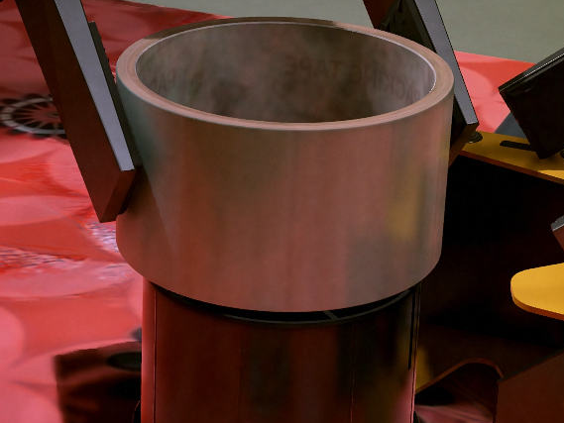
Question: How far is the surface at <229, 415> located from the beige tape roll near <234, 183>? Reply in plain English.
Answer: Approximately 6.7 cm.

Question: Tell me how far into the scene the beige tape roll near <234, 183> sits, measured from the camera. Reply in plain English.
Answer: It's about 42.6 cm away.

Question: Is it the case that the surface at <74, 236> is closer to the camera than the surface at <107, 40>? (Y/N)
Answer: Y

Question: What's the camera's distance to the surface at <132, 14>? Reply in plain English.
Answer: It's about 91.5 cm away.

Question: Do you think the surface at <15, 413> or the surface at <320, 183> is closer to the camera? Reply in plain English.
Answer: The surface at <320, 183>.

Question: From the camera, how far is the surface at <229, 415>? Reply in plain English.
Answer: Looks like 45.8 cm.

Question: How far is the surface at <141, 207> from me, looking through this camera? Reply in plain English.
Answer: 44.5 cm or so.

